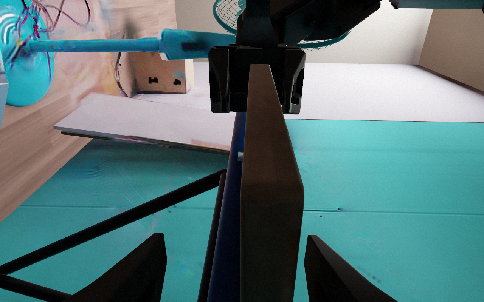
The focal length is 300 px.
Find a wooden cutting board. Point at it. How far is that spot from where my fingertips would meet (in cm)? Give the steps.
Where the fingertips would meet: pixel (235, 247), depth ~ 10.6 cm
Wooden cutting board: pixel (276, 185), depth ~ 7.8 cm
Forward = object depth - fingertip depth = 7.8 - 10.6 = -2.8 cm
Right of the fingertips ~ 1.1 cm
Down from the fingertips ~ -2.5 cm
Total distance = sqrt(forward**2 + right**2 + down**2) = sqrt((-2.8)**2 + 1.1**2 + (-2.5)**2) = 3.9 cm
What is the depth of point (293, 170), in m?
0.084
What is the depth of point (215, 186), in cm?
39.1
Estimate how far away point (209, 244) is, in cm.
27.5
